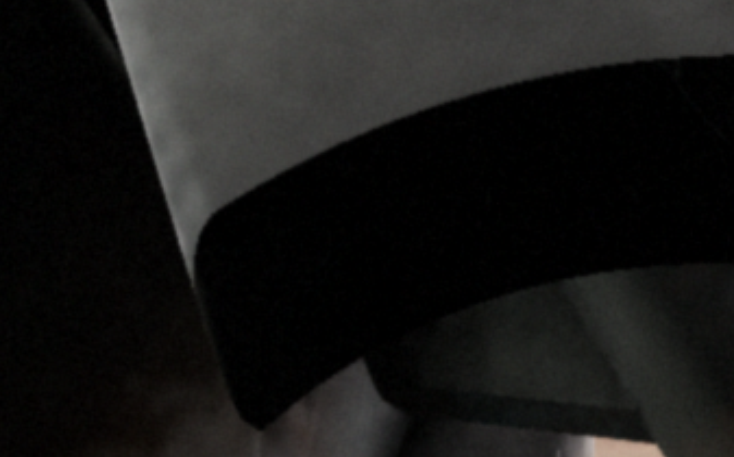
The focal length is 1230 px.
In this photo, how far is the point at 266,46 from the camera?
0.019 m

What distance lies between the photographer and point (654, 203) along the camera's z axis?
0.018 metres

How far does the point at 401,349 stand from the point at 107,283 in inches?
0.62

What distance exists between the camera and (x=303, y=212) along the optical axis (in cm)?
1.9

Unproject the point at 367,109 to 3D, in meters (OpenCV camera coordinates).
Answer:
(0.000, -0.002, 0.018)

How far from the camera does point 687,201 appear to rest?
18mm

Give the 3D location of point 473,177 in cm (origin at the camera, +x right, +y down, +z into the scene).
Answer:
(0.2, -0.1, 1.9)

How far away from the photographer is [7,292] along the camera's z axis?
25mm

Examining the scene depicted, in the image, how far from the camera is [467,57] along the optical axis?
1.8cm

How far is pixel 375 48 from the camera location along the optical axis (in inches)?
0.74

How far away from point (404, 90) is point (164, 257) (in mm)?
16

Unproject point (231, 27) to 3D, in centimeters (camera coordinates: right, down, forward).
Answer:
(-0.2, -0.3, 2.0)

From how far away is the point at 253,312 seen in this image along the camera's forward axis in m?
0.019

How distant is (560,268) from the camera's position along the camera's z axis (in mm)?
18

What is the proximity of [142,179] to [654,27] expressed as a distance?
1.7 centimetres
